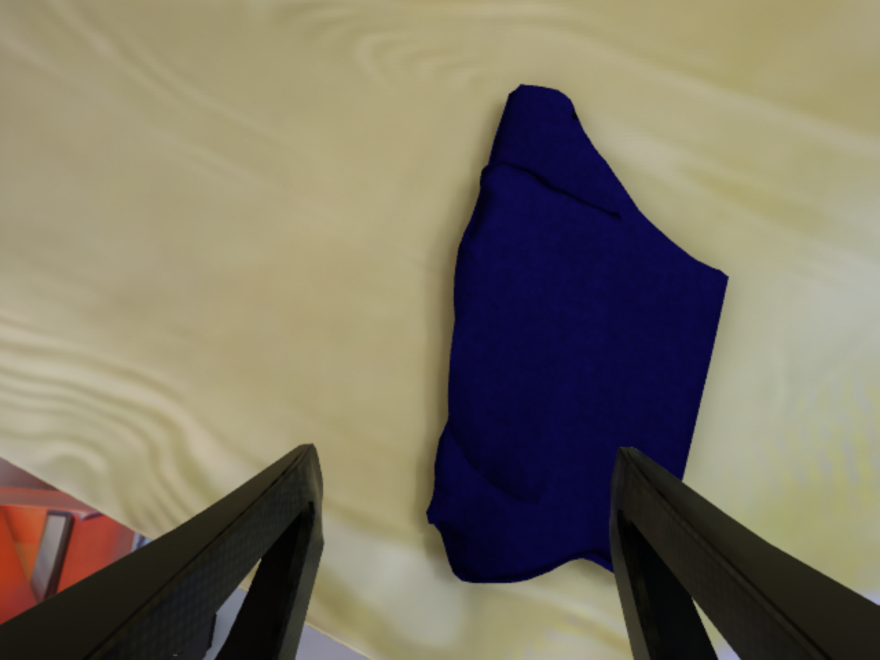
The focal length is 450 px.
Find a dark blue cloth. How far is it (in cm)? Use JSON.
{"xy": [611, 355], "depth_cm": 14.8}
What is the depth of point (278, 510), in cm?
7.8
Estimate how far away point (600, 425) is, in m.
0.144
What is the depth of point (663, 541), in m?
0.071
